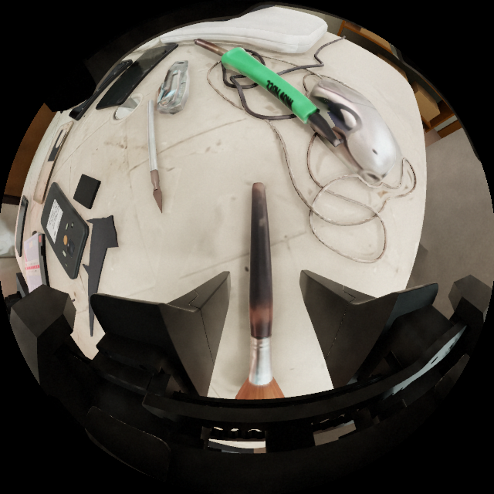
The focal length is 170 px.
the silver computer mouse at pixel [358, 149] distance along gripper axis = 2.7 centimetres
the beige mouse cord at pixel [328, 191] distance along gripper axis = 3.7 centimetres
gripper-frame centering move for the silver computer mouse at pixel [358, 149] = 7.8 centimetres right / 9.6 centimetres up
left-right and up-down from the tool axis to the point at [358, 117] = 7.9 centimetres right / 12.5 centimetres up
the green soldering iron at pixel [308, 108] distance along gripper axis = 3.7 centimetres
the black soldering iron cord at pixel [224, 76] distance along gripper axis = 7.8 centimetres
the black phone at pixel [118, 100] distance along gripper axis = 8.1 centimetres
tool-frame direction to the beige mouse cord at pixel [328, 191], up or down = up
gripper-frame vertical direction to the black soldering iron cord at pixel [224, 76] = up
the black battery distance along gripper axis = 4.4 centimetres
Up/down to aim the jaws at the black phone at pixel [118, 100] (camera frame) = up
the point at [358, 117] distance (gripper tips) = 15.1 centimetres
